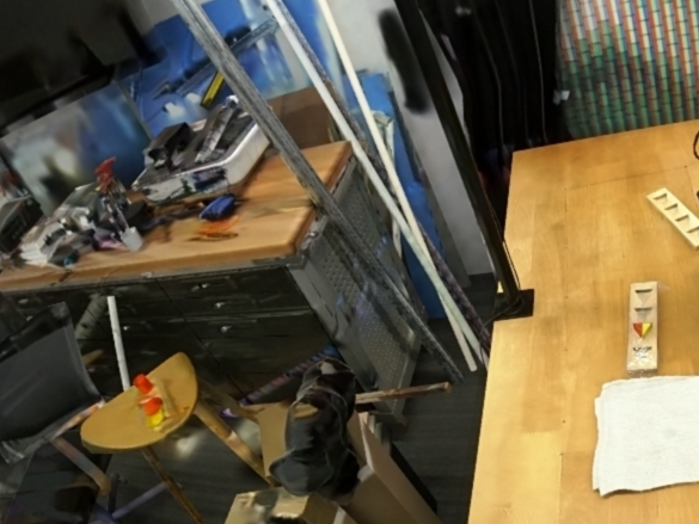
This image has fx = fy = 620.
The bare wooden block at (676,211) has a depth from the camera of 1.21 metres.
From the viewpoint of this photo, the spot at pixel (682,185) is 1.26 metres away.
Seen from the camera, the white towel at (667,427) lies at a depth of 0.86 metres.
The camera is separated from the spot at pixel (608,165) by 1.44 metres.
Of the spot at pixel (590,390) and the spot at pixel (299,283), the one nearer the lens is the spot at pixel (590,390).
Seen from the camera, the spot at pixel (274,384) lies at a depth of 2.17 metres.
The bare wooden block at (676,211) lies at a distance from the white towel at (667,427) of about 0.55 metres.
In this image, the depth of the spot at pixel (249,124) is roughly 2.02 metres.
